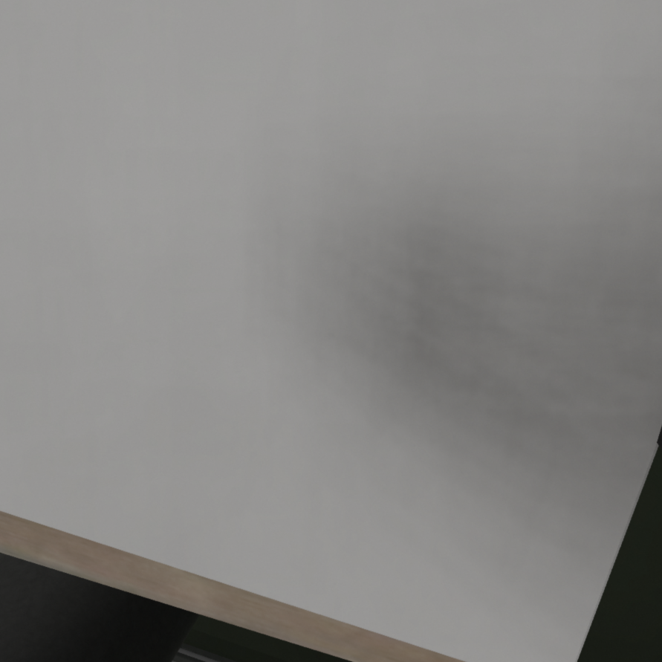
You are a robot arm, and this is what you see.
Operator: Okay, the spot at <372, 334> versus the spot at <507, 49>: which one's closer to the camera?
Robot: The spot at <507, 49>
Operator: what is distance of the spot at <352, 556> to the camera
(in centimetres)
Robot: 16.5 cm
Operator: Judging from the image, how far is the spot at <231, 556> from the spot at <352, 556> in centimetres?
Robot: 3.4 cm
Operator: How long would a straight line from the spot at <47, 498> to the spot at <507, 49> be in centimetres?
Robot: 16.3 cm
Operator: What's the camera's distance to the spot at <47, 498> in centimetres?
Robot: 18.7 cm
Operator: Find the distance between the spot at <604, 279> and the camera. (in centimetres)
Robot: 12.5 cm
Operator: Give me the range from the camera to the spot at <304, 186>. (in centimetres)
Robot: 13.4 cm
